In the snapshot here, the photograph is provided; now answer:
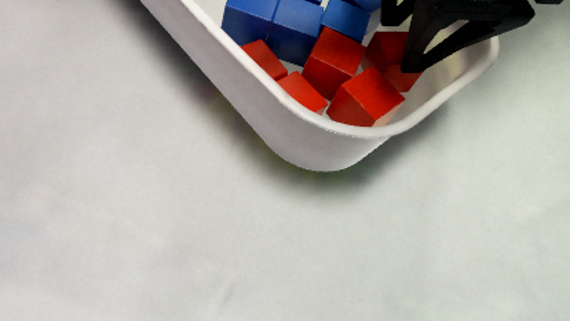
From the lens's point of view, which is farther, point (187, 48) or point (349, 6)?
point (349, 6)

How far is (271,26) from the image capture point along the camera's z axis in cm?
30.3

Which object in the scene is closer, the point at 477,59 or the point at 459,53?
the point at 477,59

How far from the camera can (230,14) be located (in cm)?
30.2

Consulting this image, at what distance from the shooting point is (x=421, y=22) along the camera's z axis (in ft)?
0.82

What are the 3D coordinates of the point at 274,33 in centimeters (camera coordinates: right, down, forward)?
(-0.7, -8.4, 30.8)

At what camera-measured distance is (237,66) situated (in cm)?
25.5

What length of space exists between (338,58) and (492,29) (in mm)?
91

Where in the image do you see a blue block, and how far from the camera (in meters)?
(251, 17), 0.300 meters

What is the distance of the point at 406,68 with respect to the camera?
303 millimetres

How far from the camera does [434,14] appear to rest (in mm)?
235

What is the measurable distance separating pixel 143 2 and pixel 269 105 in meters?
0.13

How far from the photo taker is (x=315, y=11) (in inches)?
12.42

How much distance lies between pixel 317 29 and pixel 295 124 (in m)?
0.09

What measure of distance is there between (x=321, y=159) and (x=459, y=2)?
4.31 inches

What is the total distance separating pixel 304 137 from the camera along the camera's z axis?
253 millimetres

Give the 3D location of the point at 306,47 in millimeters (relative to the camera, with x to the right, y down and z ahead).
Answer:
(14, -76, 312)

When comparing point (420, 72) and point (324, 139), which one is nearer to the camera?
point (324, 139)
